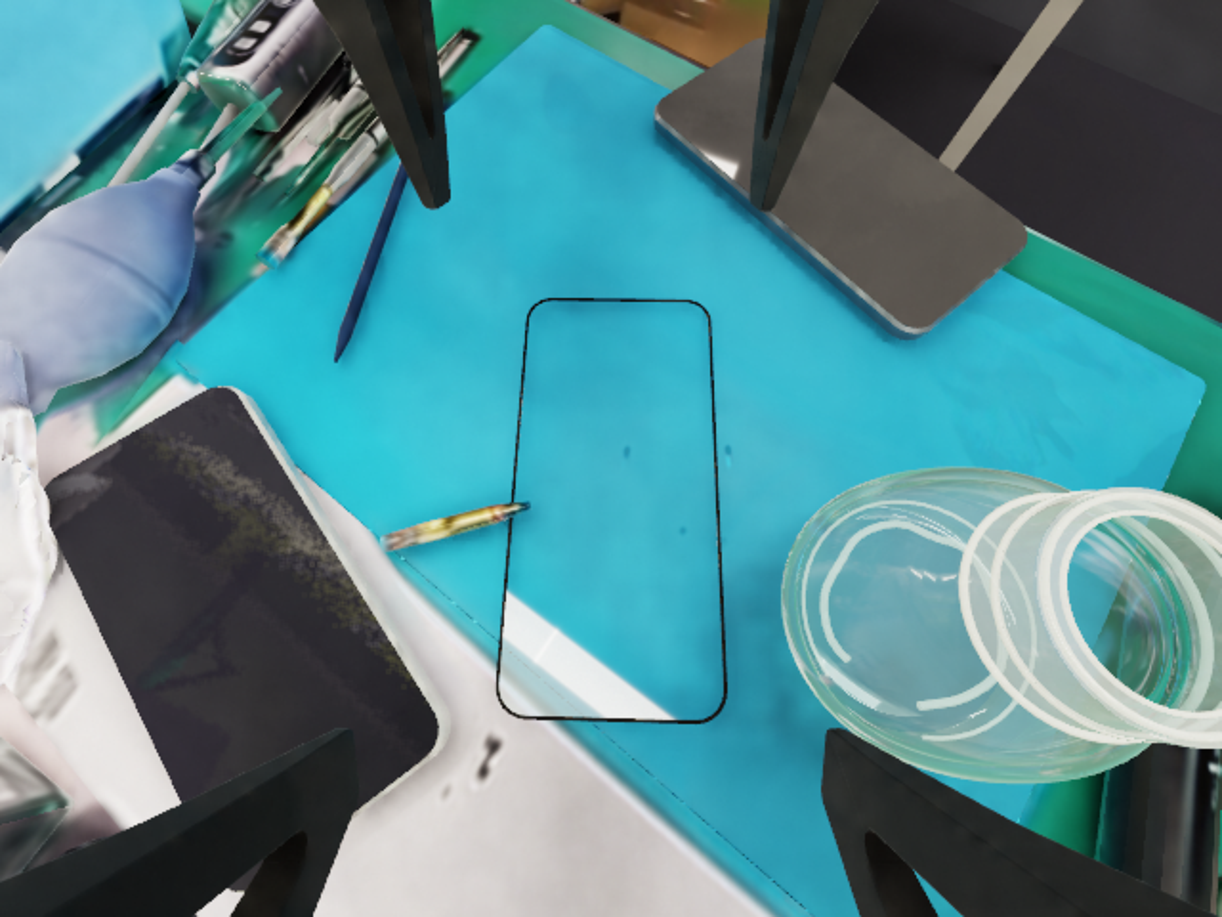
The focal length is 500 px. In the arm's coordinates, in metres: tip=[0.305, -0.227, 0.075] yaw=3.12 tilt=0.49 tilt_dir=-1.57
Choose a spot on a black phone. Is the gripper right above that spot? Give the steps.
Black phone: pixel (239, 614)
Where the gripper would land: (601, 699)
Offset right in the image: about -0.113 m
Offset up in the image: about 0.025 m
Image right, in the arm's axes = (cos(yaw), sin(yaw)) = (cos(3.12), sin(3.12)) = (-1.000, 0.022)
Image up, in the arm's axes = (-sin(yaw), cos(yaw)) = (-0.022, -1.000)
Move = offset right * image right + offset up * image up = -0.113 * (-1.000, 0.022) + 0.025 * (-0.022, -1.000) = (0.112, -0.027) m
Target = tip + move = (0.305, -0.227) + (0.112, -0.027) = (0.417, -0.254) m
Length of the move = sqrt(0.112^2 + (-0.027)^2) = 0.115 m
Lined up (within 0.02 m)? 0.115 >= 0.02, so no
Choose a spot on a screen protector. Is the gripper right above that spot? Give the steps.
Screen protector: pixel (613, 449)
Where the gripper would land: (601, 699)
Offset right in the image: about 0.003 m
Offset up in the image: about 0.080 m
Image right, in the arm's axes = (cos(yaw), sin(yaw)) = (cos(3.12), sin(3.12)) = (-1.000, 0.022)
Image up, in the arm's axes = (-sin(yaw), cos(yaw)) = (-0.022, -1.000)
Move = offset right * image right + offset up * image up = 0.003 * (-1.000, 0.022) + 0.080 * (-0.022, -1.000) = (-0.005, -0.080) m
Target = tip + move = (0.305, -0.227) + (-0.005, -0.080) = (0.300, -0.307) m
Length of the move = sqrt((-0.005)^2 + (-0.080)^2) = 0.080 m
Lined up (within 0.02 m)? 0.080 >= 0.02, so no
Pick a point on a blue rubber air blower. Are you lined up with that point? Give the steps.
Blue rubber air blower: pixel (90, 251)
Where the gripper would land: (601, 699)
Offset right in the image: about -0.169 m
Offset up in the image: about 0.138 m
Image right, in the arm's axes = (cos(yaw), sin(yaw)) = (cos(3.12), sin(3.12)) = (-1.000, 0.022)
Image up, in the arm's axes = (-sin(yaw), cos(yaw)) = (-0.022, -1.000)
Move = offset right * image right + offset up * image up = -0.169 * (-1.000, 0.022) + 0.138 * (-0.022, -1.000) = (0.166, -0.142) m
Target = tip + move = (0.305, -0.227) + (0.166, -0.142) = (0.471, -0.369) m
Length of the move = sqrt(0.166^2 + (-0.142)^2) = 0.218 m
Lined up (within 0.02 m)? 0.218 >= 0.02, so no
